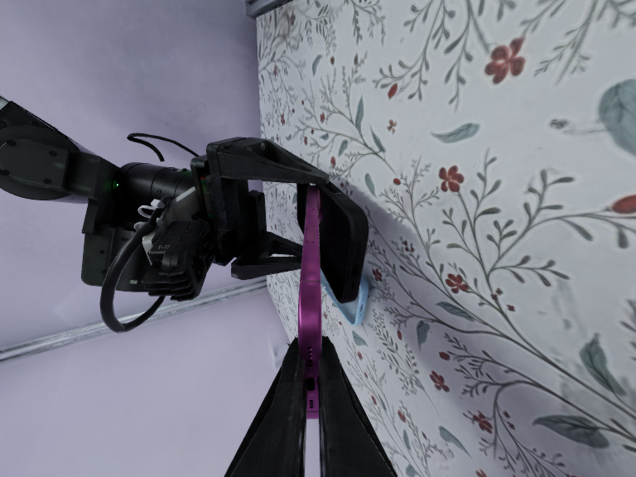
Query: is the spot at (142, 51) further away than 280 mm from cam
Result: yes
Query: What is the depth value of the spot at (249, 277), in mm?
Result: about 224 mm
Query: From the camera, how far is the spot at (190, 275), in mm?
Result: about 136 mm
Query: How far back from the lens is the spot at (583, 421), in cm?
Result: about 11.9 cm
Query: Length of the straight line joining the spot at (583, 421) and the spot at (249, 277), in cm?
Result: about 23.4 cm
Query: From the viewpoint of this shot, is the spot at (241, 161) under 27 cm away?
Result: yes
